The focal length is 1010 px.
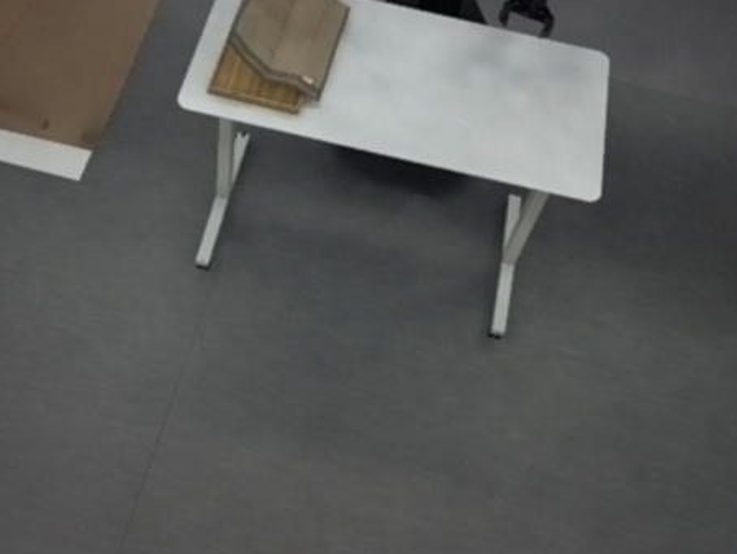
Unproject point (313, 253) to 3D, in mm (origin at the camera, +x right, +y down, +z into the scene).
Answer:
(-192, -83, 3532)

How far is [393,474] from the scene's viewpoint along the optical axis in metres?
3.126

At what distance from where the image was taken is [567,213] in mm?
3813

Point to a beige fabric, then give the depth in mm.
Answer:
(305, 25), 2950 mm

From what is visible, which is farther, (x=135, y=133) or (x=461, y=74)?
(x=135, y=133)

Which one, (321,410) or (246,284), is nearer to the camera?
(321,410)

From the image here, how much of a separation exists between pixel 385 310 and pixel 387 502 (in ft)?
2.252

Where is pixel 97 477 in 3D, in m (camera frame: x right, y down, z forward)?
(-0.809, 0.599, 2.962)

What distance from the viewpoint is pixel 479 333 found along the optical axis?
11.355 ft

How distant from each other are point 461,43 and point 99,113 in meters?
1.428

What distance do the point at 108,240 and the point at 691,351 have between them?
2.048 meters

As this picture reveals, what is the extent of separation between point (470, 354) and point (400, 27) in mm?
1094

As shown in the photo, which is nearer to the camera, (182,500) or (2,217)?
(182,500)

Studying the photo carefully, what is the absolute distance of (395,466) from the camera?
10.310ft

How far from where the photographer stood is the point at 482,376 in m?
3.371

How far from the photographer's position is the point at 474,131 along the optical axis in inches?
113.20

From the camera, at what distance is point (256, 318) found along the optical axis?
10.991 ft

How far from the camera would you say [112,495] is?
2939mm
